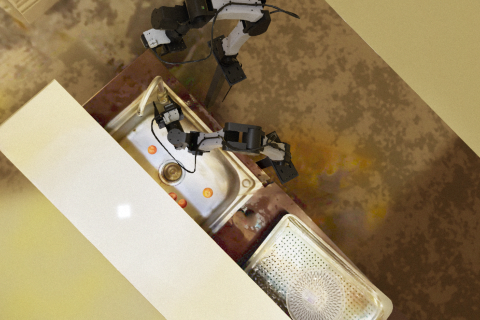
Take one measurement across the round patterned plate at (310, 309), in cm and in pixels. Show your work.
Real size ≈ 24.1 cm
Edges: (286, 299), (345, 299)
Apparent size = 345 − 286 = 59 px
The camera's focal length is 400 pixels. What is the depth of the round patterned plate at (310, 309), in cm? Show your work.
Distance = focal length × real size / apparent size = 400 × 24.1 / 59 = 163.4 cm
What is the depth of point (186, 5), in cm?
115.8
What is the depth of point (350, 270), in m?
1.613
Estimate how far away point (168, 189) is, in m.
1.774
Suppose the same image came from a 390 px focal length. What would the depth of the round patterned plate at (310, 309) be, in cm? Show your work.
Distance = focal length × real size / apparent size = 390 × 24.1 / 59 = 159.3 cm
